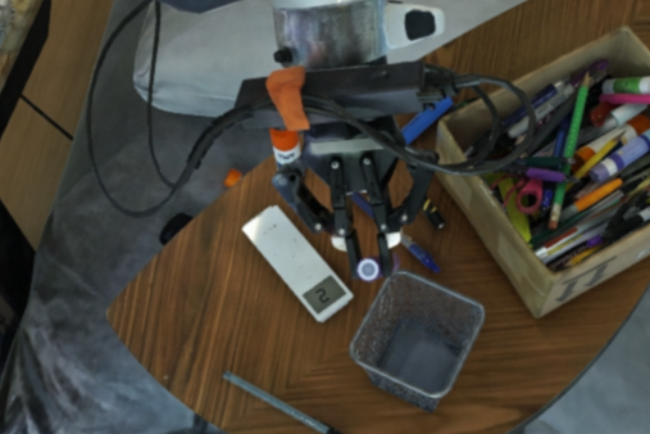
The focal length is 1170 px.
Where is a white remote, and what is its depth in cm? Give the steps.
Position in the image: (300, 277)
Endpoints: (258, 215), (336, 309)
Size in the image = sqrt((336 - 258)**2 + (309 - 215)**2) = 122 px
Actual size ~ 12.9 cm
Depth = focal length * actual size / size in the image = 1170 * 12.9 / 122 = 123.7 cm
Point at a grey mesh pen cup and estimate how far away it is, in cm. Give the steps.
Position in the image: (408, 353)
Endpoints: (366, 313), (463, 362)
Size in the image = sqrt((463 - 366)**2 + (362 - 313)**2) = 109 px
Actual size ~ 9.8 cm
Depth = focal length * actual size / size in the image = 1170 * 9.8 / 109 = 105.2 cm
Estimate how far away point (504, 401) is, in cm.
113.2
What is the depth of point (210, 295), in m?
1.170
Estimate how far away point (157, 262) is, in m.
1.185
